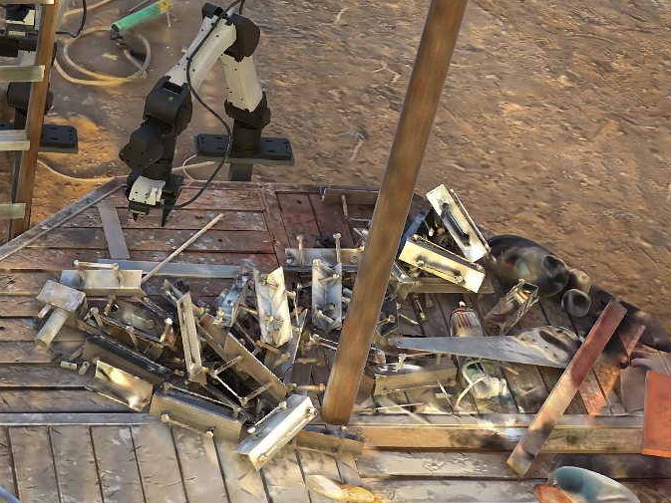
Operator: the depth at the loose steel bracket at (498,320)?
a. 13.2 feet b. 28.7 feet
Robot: a.
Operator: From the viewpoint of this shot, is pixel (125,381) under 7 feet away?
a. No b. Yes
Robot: a.
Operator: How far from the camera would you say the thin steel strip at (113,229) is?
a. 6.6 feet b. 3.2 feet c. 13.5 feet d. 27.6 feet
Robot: c.
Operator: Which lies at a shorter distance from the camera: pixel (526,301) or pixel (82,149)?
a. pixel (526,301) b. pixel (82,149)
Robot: a.
